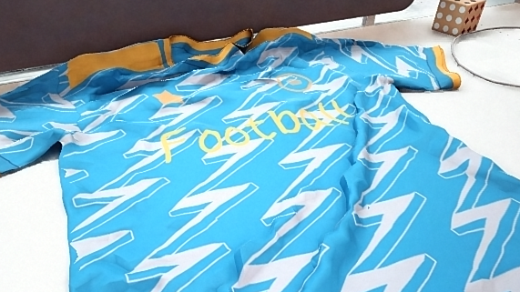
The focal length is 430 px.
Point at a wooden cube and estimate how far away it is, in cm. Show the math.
Pixel: (463, 18)
Edges: (437, 8), (478, 20)
Apparent size = sqrt((478 - 437)**2 + (20 - 8)**2) = 43 px
Real size ~ 8.0 cm
Distance from the camera = focal length * real size / apparent size = 430 * 8.0 / 43 = 80.0 cm
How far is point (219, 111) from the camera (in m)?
0.569
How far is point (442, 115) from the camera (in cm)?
56.8
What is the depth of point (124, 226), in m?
0.401
